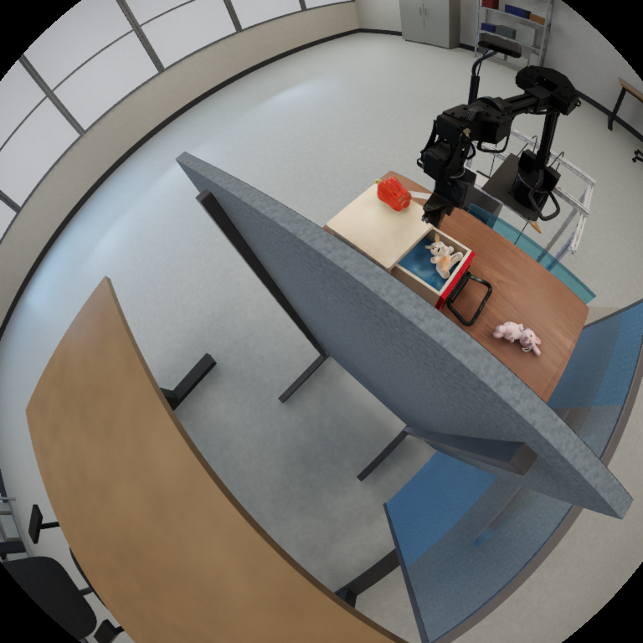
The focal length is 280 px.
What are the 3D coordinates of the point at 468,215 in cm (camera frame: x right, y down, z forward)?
(34.2, -24.6, 54.8)

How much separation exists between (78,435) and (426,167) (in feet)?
3.352

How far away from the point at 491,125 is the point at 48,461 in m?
1.373

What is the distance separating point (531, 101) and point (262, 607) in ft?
3.171

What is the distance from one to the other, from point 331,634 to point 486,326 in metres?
0.680

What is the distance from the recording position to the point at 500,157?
24.23 inches

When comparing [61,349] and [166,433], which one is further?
[61,349]

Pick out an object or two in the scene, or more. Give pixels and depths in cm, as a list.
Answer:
- pink plush rabbit [516, 330]: 41.5 cm
- plush toy animal [447, 260]: 44.4 cm
- red bell pepper [386, 188]: 43.3 cm

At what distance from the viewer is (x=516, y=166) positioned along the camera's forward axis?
569mm

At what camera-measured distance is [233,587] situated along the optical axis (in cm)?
35.0

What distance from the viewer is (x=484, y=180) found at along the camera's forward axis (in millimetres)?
571

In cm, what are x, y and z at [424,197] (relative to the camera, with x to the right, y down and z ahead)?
(24.7, -29.9, 58.8)

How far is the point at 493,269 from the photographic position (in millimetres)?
492

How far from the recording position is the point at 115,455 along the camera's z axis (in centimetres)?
49.7

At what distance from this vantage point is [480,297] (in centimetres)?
47.9

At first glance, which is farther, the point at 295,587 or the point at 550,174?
the point at 550,174

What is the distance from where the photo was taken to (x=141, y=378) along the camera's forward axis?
0.555 metres

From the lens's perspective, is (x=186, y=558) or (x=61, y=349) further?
(x=61, y=349)
